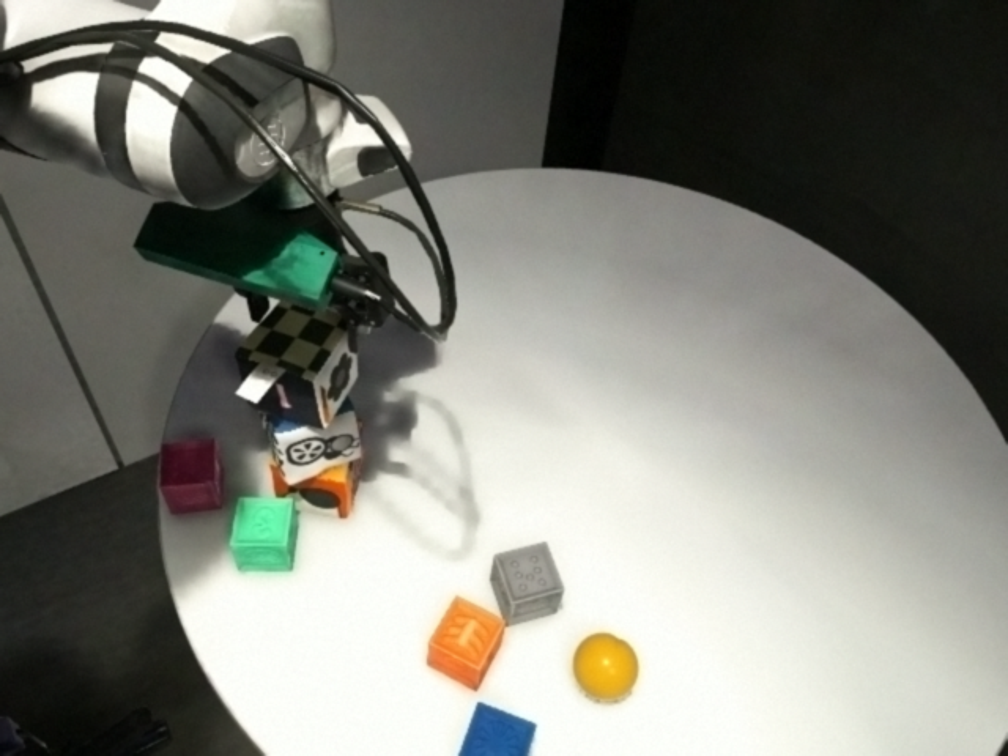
<question>What's the distance to the orange cube at (x=474, y=629) from the camera position? Use a full sentence.</question>
<answer>Judging by eye, the orange cube at (x=474, y=629) is 30.9 in from the camera.</answer>
<question>What would you say the width of the round fruit is? Use a full sentence.</question>
<answer>To grasp the round fruit, the gripper must open about 2.4 in.</answer>
<question>If I'm looking through this camera, how far away is the grey cube at (x=523, y=596)? Use a full sentence.</question>
<answer>Judging by eye, the grey cube at (x=523, y=596) is 32.0 in from the camera.</answer>
<question>What's the straight distance from the mint green cube at (x=262, y=542) over to the grey cube at (x=523, y=596)? Use a full sentence.</question>
<answer>The direct distance between the mint green cube at (x=262, y=542) and the grey cube at (x=523, y=596) works out to 10.1 in.</answer>
